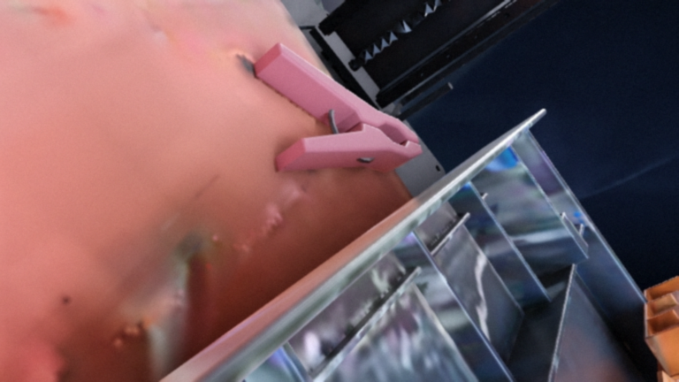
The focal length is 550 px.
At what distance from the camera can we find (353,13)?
690 millimetres

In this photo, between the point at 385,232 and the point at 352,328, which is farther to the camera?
the point at 352,328

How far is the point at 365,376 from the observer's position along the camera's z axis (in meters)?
0.096

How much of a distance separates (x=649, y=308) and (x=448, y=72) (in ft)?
1.904

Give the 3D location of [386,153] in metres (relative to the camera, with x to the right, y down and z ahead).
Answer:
(0.013, -0.010, 0.146)

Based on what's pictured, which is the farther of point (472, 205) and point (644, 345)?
point (644, 345)

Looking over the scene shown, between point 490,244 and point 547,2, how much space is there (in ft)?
1.990

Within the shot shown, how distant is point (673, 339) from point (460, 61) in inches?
23.82

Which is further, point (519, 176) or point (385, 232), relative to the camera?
point (519, 176)

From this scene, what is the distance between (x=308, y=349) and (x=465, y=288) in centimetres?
6.7

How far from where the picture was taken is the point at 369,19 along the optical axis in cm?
71.3

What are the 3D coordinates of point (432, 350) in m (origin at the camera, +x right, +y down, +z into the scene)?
(0.020, 0.034, 0.117)

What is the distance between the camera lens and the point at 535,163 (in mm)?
227

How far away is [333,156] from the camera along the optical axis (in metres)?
0.129

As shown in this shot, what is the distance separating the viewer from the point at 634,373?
0.709ft

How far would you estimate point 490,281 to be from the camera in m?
0.160

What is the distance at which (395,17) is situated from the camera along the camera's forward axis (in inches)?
27.61
